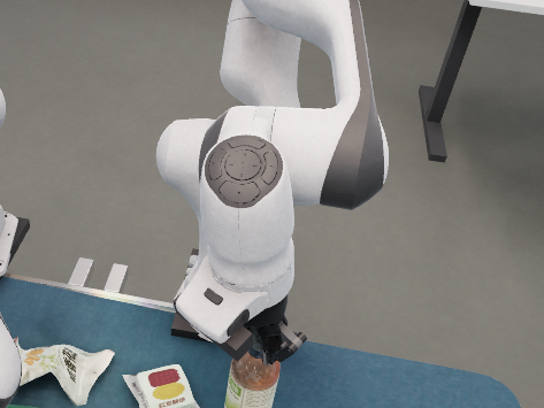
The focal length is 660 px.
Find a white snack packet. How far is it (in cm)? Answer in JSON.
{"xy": [170, 401], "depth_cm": 102.1}
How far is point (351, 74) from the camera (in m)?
0.67
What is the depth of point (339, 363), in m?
1.14
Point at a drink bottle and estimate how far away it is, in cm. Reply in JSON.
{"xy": [250, 380], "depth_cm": 84.4}
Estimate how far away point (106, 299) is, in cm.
120.5
